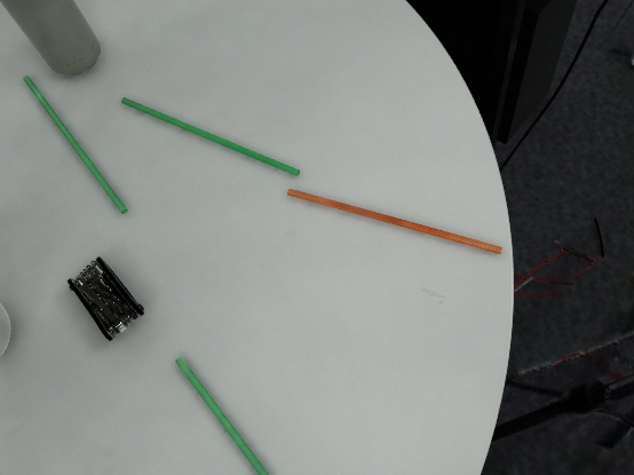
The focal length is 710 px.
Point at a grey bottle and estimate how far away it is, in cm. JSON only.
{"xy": [49, 8], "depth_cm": 79.7}
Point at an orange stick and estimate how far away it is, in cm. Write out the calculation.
Position in the image: (366, 213)
Endpoints: (287, 191), (501, 250)
Size in the image = √((501 - 287)² + (250 - 191)²) = 222 px
True size ≈ 24.6 cm
Depth = focal length × true size / size in the image = 710 × 24.6 / 222 = 78.7 cm
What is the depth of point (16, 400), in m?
0.72
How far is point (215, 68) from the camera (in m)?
0.90
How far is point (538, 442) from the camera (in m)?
1.37
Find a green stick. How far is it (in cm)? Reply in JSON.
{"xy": [84, 156], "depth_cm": 83.9}
